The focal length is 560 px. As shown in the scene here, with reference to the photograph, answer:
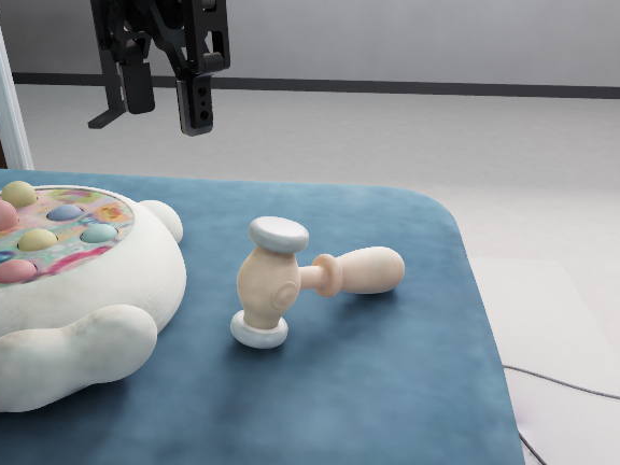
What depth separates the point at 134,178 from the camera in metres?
0.580

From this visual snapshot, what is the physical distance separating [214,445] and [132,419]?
47 millimetres

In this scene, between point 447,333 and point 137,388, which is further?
point 447,333

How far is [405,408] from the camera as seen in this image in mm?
291

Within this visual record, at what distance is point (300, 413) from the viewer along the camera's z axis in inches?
11.37

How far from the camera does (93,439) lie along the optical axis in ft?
0.906

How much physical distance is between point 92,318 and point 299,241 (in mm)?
111

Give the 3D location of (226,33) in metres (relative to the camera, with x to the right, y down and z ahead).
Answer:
(-0.052, -0.124, 0.354)

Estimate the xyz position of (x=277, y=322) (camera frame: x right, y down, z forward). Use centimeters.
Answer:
(-1.9, 5.3, 33.2)

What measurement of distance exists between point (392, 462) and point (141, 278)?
17.9cm

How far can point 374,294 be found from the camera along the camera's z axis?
38.6cm

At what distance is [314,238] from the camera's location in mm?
460

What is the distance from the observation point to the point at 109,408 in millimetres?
294

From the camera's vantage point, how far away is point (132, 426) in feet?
0.929

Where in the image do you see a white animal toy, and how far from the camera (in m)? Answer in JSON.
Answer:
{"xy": [109, 276], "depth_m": 0.325}

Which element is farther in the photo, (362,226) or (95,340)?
(362,226)

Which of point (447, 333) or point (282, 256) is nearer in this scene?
point (282, 256)

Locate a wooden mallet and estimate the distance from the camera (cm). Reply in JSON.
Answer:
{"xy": [281, 276], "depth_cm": 31.2}

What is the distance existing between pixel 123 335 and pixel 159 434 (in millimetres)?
52
